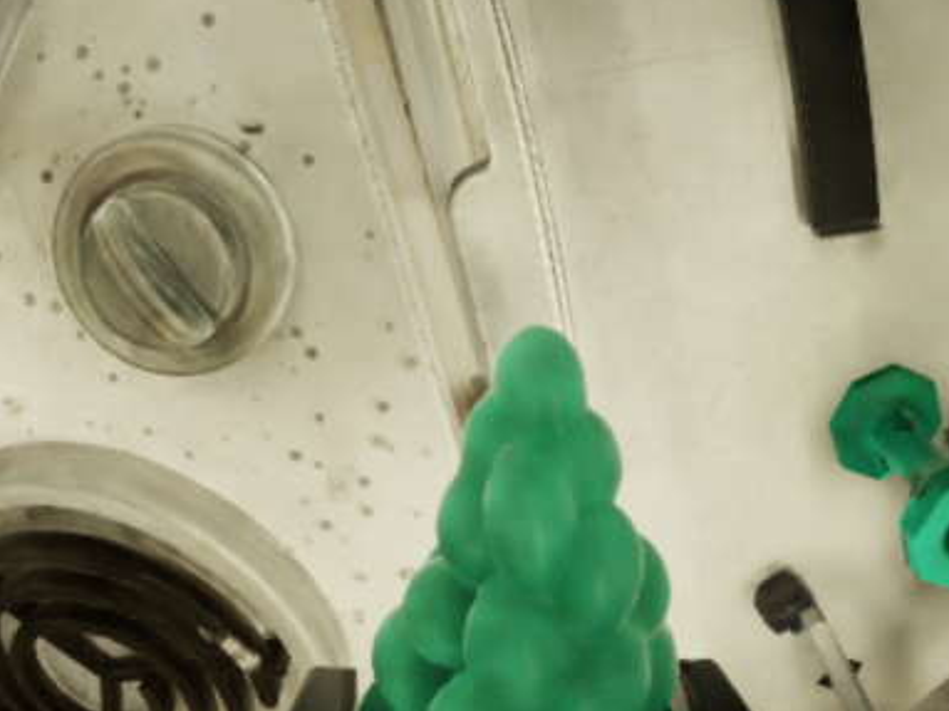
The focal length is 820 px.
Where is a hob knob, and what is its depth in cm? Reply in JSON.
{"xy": [127, 276], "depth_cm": 14.1}
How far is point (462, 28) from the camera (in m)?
0.26
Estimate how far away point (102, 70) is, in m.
0.14
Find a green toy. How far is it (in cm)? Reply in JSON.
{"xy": [511, 697], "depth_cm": 7.5}
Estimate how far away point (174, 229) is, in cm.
14.7
